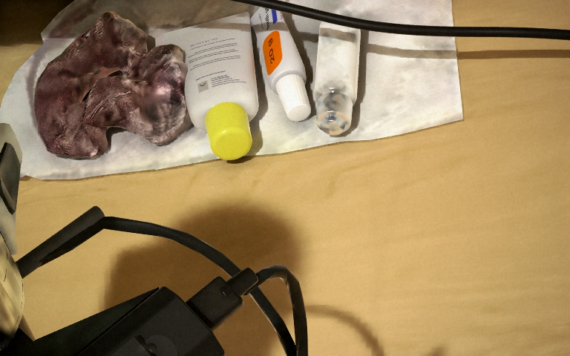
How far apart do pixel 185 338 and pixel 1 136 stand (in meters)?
0.12

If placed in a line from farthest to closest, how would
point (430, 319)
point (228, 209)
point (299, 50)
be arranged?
point (299, 50) > point (228, 209) > point (430, 319)

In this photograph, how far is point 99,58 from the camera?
1022mm

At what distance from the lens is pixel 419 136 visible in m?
0.97

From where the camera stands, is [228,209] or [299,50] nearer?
[228,209]

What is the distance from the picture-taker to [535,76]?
0.98 metres

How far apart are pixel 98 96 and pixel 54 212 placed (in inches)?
2.89

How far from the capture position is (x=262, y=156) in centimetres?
98.0

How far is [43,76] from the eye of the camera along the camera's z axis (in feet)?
3.35

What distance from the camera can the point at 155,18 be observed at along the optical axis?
1072 millimetres

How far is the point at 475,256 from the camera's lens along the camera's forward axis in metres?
0.90

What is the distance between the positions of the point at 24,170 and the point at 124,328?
372 mm

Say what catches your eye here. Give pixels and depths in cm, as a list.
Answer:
- white squeeze tube [219, 45]: 102.2 cm
- little squeeze tube [284, 69]: 99.1 cm

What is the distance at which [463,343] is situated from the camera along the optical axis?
86.8 centimetres

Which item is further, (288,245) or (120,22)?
(120,22)

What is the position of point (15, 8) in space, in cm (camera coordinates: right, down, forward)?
(-17.4, -10.9, 110.6)

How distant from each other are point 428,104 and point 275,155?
9.2 cm

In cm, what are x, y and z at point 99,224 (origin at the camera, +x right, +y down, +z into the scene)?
(-7.7, 1.9, 71.4)
